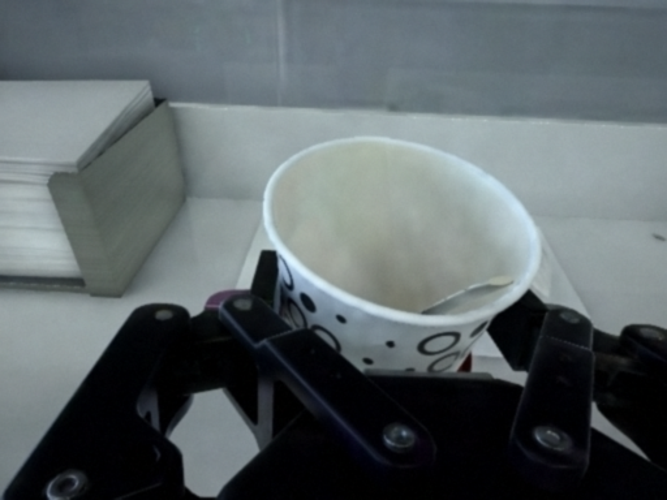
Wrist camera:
viewer distance to the napkin holder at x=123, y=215 (inches) = 14.1
Cam-frame fingertip up/down to face the spot at x=550, y=78 = up
the napkin holder left-right offset relative to the gripper (inches) = left 6.9
L/R offset from the fingertips to the spot at x=589, y=211 (inches) = right 10.7
hand lateral shift for the spot at x=142, y=203 (inches) = left 6.7
the spot at x=550, y=78 side relative to gripper (left/right) = right
